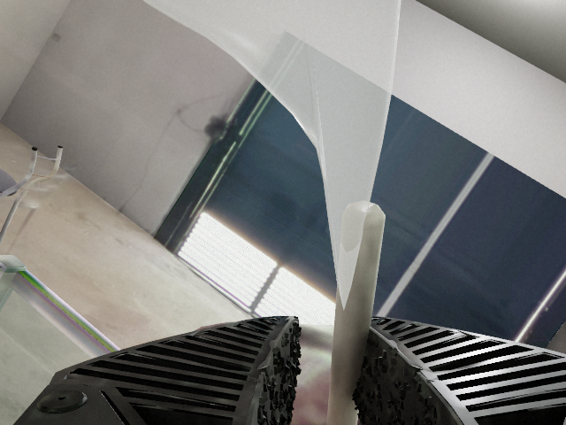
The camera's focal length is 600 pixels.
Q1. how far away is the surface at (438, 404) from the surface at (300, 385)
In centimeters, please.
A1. 6.7 centimeters

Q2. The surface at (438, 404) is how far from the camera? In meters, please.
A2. 0.068 meters

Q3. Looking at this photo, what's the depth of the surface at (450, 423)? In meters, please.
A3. 0.064 meters

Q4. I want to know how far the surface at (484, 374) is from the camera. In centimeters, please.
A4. 7.4 centimeters

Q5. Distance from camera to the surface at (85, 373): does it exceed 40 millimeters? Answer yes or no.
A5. yes

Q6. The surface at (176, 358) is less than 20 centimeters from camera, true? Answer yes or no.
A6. yes

